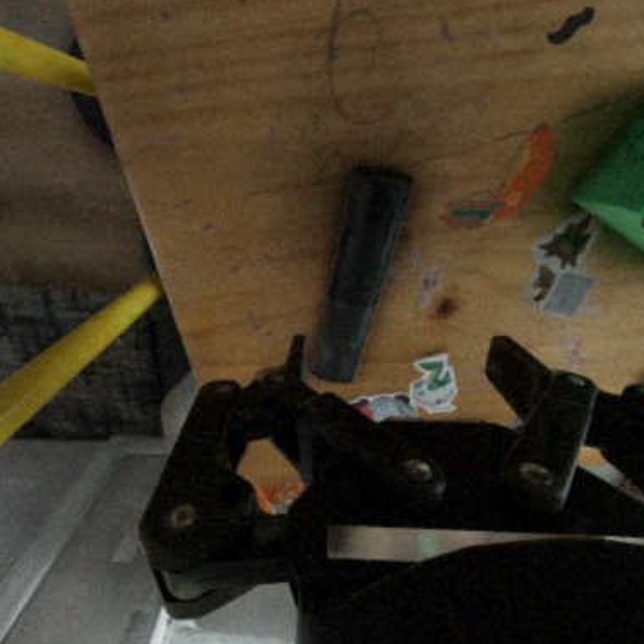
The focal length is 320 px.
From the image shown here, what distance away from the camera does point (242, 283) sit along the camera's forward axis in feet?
0.767

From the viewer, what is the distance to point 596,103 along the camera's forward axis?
0.191 m

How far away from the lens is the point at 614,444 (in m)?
0.107

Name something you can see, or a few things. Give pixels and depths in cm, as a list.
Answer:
- black remote [382, 192]: 19.3 cm

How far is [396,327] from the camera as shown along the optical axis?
9.89 inches

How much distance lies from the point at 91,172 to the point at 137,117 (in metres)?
1.138

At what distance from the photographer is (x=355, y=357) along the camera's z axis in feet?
0.805

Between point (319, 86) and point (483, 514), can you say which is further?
point (319, 86)

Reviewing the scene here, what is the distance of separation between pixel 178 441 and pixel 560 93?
0.253 meters

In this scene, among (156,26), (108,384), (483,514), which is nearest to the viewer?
(483,514)

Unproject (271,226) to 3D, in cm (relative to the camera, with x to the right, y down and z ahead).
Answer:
(-3.4, -6.2, 21.7)

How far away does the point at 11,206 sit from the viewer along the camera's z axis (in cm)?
109.0

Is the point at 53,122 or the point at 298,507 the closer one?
the point at 298,507

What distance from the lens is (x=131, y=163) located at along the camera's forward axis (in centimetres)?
19.9

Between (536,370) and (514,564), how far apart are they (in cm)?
10.3

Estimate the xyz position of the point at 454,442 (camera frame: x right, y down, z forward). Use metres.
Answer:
(0.035, 0.033, 0.086)

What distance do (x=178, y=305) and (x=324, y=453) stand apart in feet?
0.614

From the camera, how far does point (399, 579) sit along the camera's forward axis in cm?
3.9
